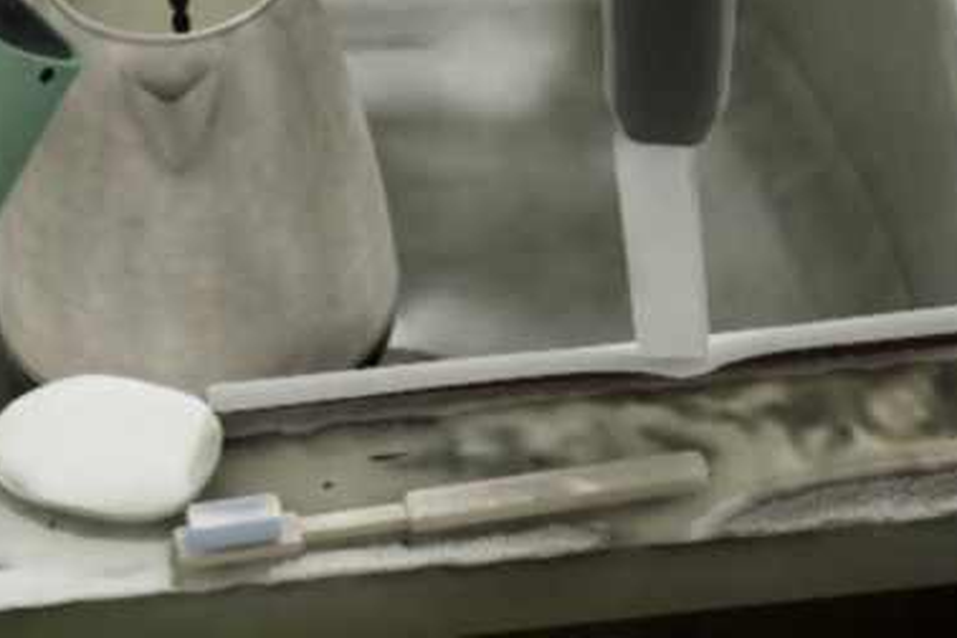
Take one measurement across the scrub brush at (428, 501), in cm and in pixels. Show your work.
Real span ≈ 14.4 cm
Edge pixels: (172, 539), (706, 462)
Span in pixels = √((706 − 172)² + (539 − 462)²) = 540 px
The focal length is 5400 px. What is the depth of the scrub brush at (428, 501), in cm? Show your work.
Distance = focal length × real span / span in pixels = 5400 × 14.4 / 540 = 144.0 cm
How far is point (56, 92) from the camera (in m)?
1.518
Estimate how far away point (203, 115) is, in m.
1.875
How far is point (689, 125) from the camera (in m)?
1.353
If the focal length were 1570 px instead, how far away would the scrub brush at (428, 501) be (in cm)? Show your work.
Distance = focal length × real span / span in pixels = 1570 × 14.4 / 540 = 41.9 cm
